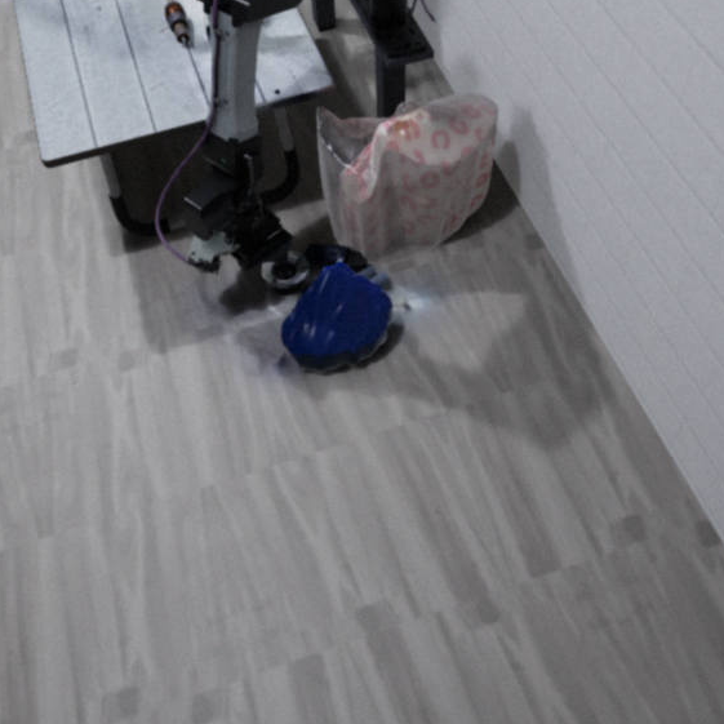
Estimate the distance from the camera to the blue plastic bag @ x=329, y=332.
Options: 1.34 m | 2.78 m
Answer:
1.34 m
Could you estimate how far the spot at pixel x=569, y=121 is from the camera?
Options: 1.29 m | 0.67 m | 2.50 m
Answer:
1.29 m
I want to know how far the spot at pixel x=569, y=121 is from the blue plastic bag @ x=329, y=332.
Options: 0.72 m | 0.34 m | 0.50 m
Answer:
0.50 m
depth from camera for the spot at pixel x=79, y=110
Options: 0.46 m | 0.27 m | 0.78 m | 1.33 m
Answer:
1.33 m
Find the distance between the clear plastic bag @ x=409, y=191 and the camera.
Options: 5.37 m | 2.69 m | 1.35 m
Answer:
1.35 m
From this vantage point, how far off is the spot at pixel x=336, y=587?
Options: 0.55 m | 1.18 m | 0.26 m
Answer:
1.18 m
